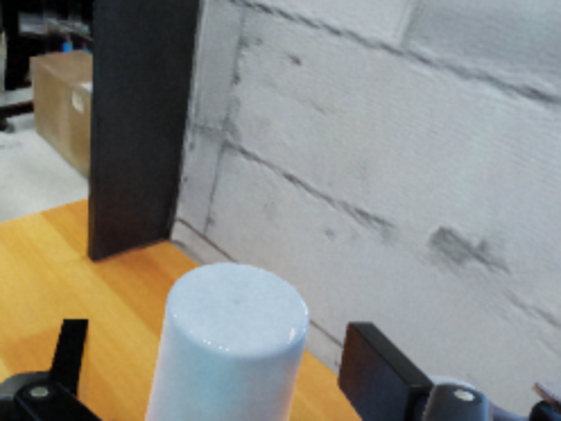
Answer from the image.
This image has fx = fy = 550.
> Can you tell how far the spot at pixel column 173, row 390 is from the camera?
approximately 14.6 cm
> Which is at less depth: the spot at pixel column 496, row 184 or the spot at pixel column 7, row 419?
the spot at pixel column 7, row 419
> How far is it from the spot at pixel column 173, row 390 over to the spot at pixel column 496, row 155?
approximately 10.8 cm
